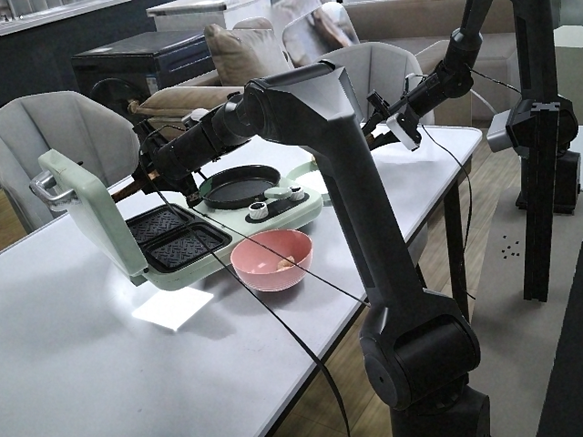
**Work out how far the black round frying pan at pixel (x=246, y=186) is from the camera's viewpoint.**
roughly 1158 millimeters

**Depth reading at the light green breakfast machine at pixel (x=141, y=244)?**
roughly 996 millimeters

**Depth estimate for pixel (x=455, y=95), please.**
roughly 1112 millimeters

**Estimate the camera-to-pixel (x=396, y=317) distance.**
roughly 512 millimeters

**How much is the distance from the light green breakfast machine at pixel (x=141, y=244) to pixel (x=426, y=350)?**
roughly 621 millimeters

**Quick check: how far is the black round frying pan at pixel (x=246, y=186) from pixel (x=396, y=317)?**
roughly 689 millimeters

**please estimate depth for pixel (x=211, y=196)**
roughly 1142 millimeters

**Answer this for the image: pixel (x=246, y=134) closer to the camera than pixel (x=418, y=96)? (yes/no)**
yes

